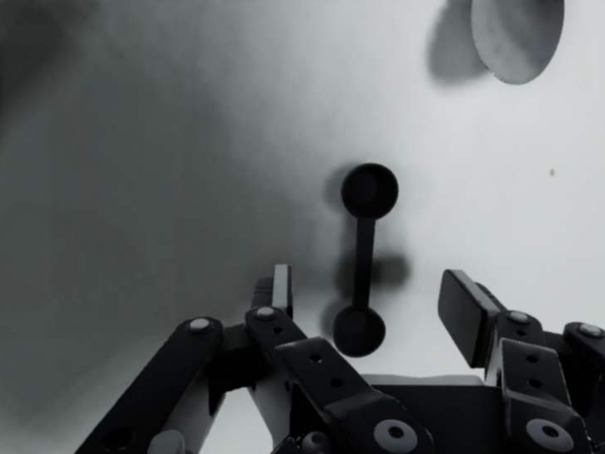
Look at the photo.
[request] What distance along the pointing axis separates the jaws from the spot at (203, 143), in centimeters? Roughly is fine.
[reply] 1 cm forward.
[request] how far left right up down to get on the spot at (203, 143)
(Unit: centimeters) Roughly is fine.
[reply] Correction is 6 cm to the left and 6 cm up.
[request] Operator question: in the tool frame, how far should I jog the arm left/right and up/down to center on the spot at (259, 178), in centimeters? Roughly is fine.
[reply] Aligning the claw with the spot at (259, 178) in the end effector's frame takes 4 cm to the left and 4 cm up.
